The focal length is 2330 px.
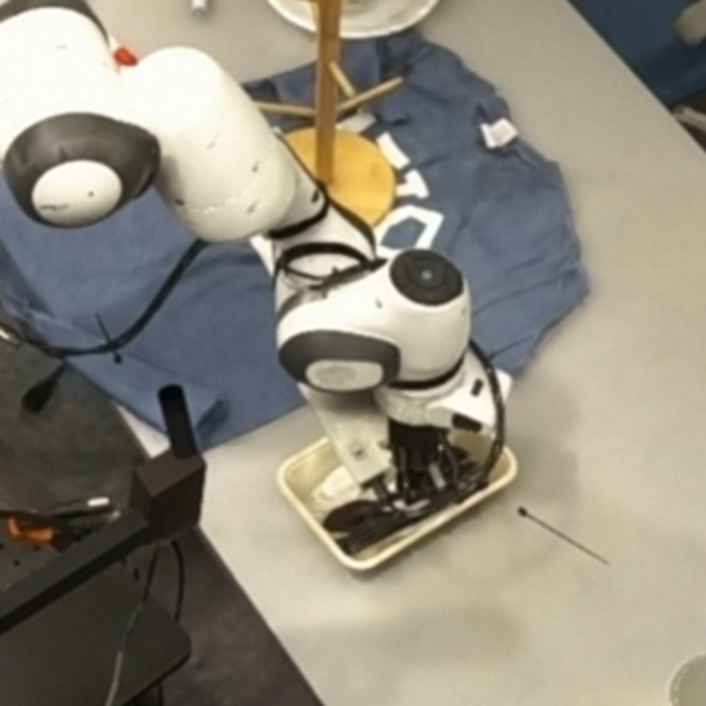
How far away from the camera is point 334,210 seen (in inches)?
85.93

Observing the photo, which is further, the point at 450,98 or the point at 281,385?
the point at 450,98

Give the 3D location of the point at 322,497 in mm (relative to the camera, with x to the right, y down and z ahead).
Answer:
(-32, 150, 2419)

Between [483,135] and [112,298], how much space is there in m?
0.479

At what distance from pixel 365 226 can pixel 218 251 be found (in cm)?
41.9

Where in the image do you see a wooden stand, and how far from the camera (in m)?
[353,169], 2.663 m

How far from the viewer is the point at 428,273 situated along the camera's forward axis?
2112 mm

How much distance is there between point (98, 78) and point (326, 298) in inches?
14.57

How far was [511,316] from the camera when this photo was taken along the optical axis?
100.86 inches

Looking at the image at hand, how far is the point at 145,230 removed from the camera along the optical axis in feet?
8.583

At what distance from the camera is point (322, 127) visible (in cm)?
256.2

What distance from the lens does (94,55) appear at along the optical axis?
6.136 feet

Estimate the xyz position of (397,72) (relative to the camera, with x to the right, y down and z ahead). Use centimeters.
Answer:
(5.3, -33.1, 276.1)

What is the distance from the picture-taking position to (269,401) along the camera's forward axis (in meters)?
2.489

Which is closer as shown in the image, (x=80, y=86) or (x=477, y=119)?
(x=80, y=86)

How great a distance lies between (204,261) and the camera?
258.8 centimetres

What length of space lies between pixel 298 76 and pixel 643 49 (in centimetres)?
66.2
